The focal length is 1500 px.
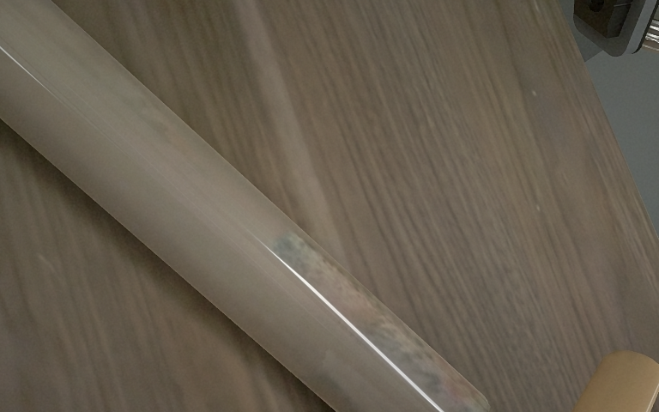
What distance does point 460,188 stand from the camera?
0.610 m

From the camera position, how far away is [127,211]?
1.504 feet

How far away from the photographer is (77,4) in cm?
50.9

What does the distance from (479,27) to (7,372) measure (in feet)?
1.056

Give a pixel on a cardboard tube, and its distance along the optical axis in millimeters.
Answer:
(106,133), 447 millimeters

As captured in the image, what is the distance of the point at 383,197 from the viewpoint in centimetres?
57.4

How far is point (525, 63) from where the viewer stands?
2.252ft

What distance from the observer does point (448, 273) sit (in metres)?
0.580

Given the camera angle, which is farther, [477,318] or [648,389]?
[477,318]

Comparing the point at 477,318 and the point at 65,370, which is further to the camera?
the point at 477,318

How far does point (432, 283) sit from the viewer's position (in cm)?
57.0

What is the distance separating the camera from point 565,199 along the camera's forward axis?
65.9cm

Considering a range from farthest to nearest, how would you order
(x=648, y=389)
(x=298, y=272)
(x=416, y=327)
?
(x=416, y=327), (x=298, y=272), (x=648, y=389)

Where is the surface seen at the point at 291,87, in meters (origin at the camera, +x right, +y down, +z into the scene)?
(-0.014, -0.045, 0.566)

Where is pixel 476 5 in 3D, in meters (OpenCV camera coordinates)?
(0.067, -0.091, 0.680)

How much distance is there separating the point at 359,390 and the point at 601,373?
191mm

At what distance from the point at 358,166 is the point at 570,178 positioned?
13.7cm
